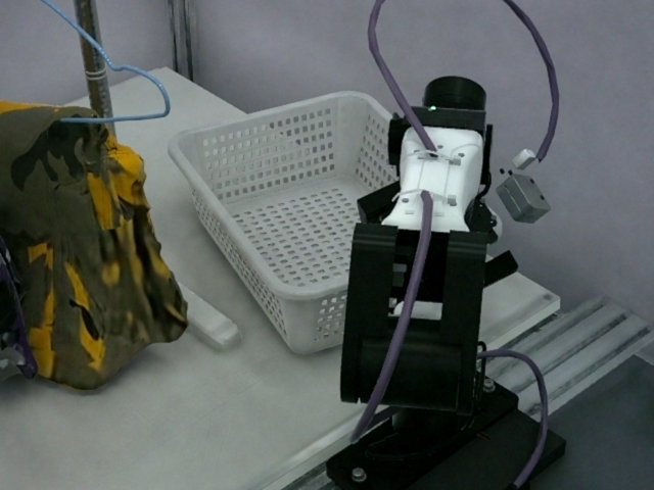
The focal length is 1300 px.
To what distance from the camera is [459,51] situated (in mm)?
1440

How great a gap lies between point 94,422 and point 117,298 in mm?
121

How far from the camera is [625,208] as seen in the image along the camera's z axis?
1.342 metres

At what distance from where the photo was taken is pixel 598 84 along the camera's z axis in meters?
1.304

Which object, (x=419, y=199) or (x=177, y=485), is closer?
(x=419, y=199)

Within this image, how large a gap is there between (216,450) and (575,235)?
470 millimetres

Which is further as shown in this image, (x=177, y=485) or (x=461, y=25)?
(x=461, y=25)

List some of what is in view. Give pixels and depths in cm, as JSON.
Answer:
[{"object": "blue hanger", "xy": [144, 116], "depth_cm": 105.6}, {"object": "white plastic basket", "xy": [294, 304], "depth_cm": 126.6}]

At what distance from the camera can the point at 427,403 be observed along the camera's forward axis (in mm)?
876

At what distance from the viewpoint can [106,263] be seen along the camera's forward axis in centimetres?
122.5

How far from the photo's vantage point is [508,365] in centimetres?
132.8

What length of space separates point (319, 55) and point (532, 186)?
0.479 m

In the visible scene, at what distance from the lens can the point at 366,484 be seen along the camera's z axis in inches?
45.04

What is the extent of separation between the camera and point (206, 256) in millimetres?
1466

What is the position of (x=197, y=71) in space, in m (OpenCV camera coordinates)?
(-0.185, -0.248, 1.857)

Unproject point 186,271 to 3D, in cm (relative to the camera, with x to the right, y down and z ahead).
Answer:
(-15.6, 2.9, 144.4)

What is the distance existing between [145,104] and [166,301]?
0.551 meters

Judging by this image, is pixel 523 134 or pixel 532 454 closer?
pixel 532 454
